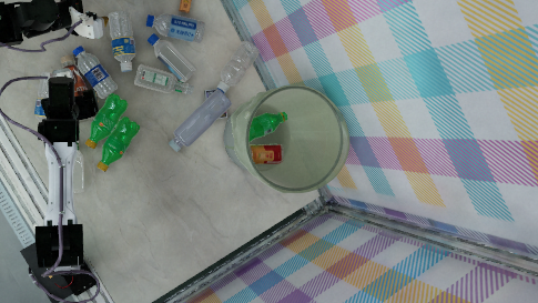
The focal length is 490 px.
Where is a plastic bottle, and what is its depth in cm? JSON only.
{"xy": [193, 26], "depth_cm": 137.6}
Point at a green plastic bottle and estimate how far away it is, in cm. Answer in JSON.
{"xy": [115, 151], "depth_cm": 133.9}
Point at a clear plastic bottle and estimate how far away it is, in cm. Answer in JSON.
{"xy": [107, 88], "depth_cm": 133.2}
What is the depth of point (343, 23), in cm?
103.7
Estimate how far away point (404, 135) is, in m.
1.05
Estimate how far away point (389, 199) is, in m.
1.25
